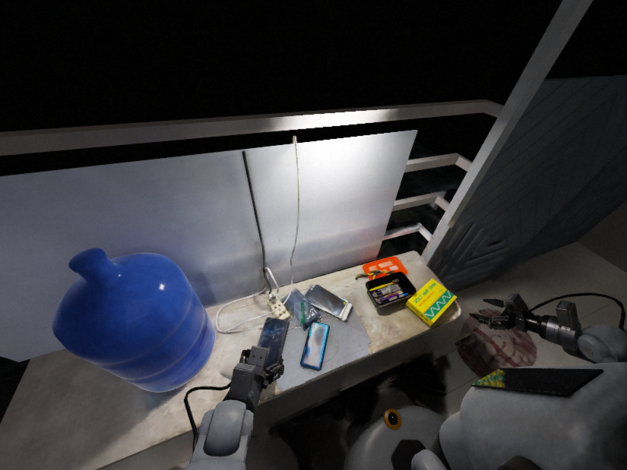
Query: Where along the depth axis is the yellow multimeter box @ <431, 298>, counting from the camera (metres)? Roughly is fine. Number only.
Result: 0.92
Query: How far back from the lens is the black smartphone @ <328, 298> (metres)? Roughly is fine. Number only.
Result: 0.93
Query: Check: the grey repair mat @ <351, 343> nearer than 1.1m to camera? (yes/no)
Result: yes
